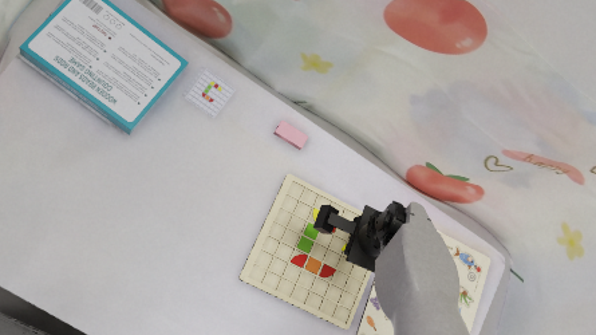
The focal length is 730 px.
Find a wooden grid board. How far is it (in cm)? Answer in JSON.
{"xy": [267, 255], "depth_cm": 129.3}
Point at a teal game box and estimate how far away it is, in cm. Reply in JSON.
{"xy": [90, 56], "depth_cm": 122.0}
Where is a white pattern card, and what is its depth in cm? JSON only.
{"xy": [217, 95], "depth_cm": 132.4}
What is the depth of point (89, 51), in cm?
122.1
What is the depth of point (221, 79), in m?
1.333
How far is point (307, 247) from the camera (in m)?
1.321
